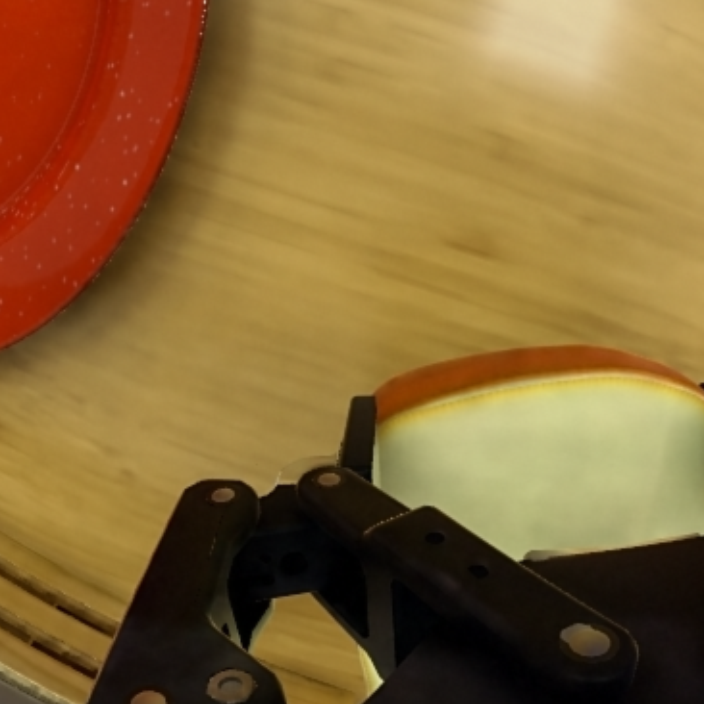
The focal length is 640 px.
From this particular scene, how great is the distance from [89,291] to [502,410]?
156 millimetres

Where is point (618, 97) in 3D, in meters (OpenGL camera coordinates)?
(0.085, 0.080, -0.180)

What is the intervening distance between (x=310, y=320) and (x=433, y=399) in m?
0.085

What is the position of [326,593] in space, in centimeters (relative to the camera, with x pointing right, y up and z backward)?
(-0.5, -4.6, -11.5)

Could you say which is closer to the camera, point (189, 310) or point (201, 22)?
point (201, 22)

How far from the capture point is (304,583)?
0.370ft

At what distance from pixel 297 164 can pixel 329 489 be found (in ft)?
0.398

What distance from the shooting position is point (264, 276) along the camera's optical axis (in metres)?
0.210

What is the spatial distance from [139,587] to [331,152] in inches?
5.84

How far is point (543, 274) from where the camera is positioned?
0.202 metres

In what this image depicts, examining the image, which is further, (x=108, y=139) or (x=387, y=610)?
(x=108, y=139)

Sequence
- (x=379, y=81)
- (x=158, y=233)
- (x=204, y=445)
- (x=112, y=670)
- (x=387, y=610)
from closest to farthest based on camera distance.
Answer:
(x=112, y=670) → (x=387, y=610) → (x=379, y=81) → (x=158, y=233) → (x=204, y=445)

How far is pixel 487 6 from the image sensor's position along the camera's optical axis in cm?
17.5

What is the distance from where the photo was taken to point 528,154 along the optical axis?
19.0cm

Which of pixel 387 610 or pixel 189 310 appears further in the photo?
pixel 189 310

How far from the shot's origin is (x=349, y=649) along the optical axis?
0.866 feet

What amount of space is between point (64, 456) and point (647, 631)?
23.1cm

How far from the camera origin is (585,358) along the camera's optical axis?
0.139 m

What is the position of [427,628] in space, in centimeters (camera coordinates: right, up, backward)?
(1.1, -4.5, -9.7)

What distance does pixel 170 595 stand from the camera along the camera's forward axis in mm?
84

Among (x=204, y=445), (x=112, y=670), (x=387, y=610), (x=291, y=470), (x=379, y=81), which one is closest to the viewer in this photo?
(x=112, y=670)

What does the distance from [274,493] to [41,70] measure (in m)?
0.171

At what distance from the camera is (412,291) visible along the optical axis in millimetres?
208
